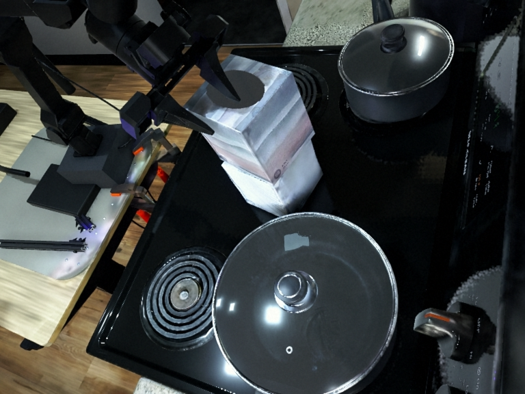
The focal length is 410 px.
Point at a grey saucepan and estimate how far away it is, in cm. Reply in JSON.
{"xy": [425, 102], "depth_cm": 70.5}
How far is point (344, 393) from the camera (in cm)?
56.1
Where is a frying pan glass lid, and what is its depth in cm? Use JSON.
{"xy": [328, 283], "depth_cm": 55.0}
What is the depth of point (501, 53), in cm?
48.4
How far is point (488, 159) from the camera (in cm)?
43.0
